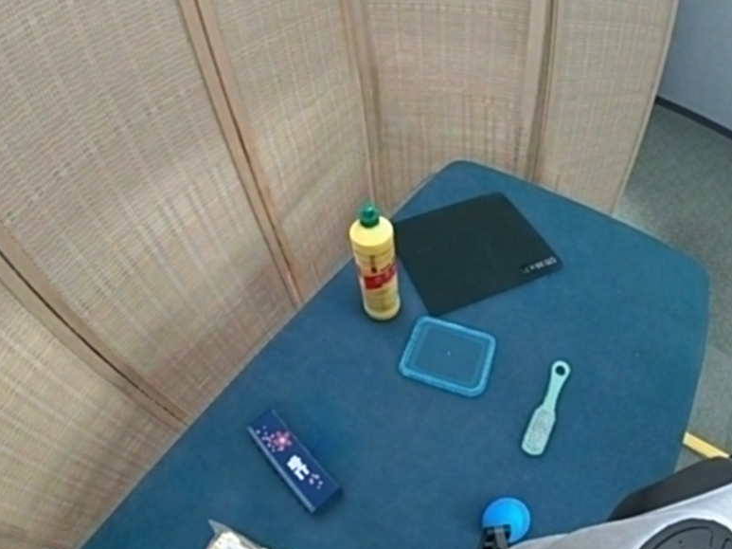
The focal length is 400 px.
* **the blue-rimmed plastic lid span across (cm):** 13.8
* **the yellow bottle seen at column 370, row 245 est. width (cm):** 5.7
